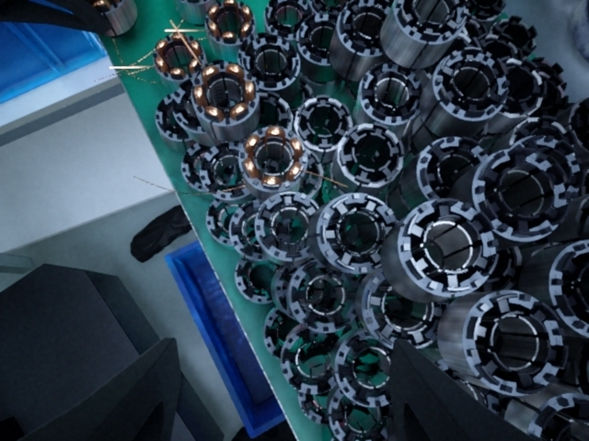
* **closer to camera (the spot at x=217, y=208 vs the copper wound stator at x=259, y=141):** The copper wound stator at x=259, y=141.
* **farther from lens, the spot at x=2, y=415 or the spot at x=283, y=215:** The spot at x=2, y=415.
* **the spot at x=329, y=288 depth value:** 27 cm.
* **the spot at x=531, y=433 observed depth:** 16 cm.
